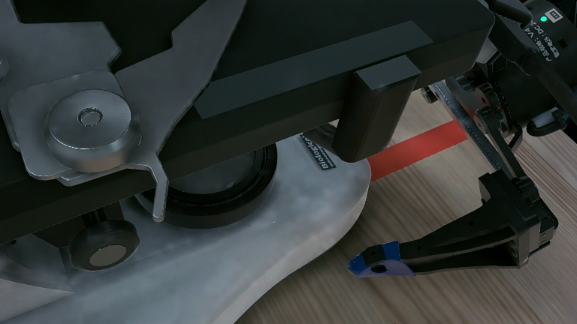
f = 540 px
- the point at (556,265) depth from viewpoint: 32.1cm
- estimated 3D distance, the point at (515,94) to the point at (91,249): 20.4cm
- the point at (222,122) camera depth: 11.7cm
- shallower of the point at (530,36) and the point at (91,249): the point at (91,249)
